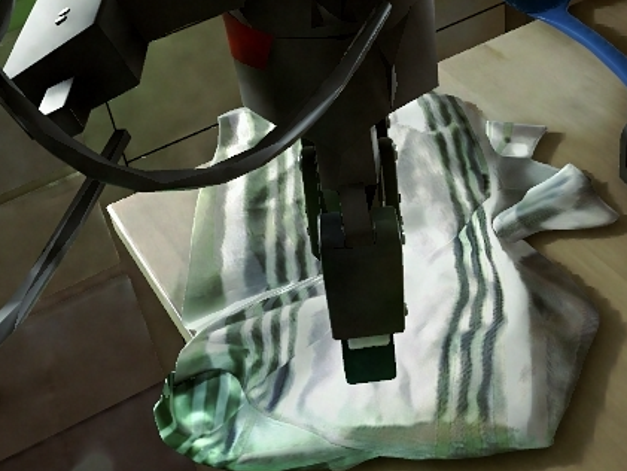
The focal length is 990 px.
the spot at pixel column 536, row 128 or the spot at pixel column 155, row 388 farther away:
the spot at pixel column 155, row 388
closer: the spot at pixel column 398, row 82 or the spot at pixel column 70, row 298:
the spot at pixel column 398, row 82
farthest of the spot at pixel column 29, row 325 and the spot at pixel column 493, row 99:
the spot at pixel column 29, row 325
